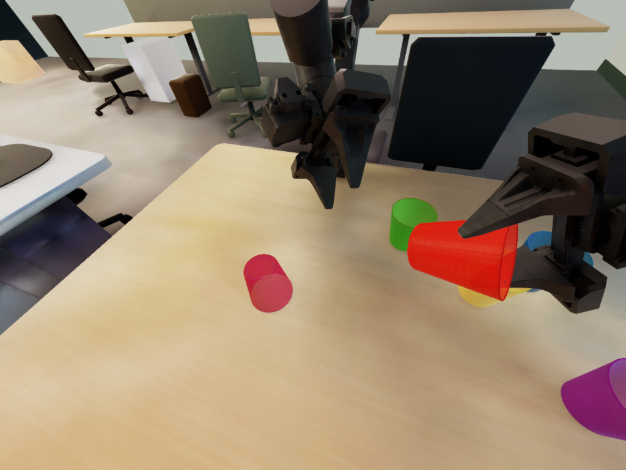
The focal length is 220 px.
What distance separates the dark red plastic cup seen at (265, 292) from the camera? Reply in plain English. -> The camera is 13.4 in from the dark red plastic cup seen at (265, 292).
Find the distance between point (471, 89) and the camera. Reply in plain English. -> 31.9 in from the camera.
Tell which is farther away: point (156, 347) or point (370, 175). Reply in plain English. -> That's point (370, 175).
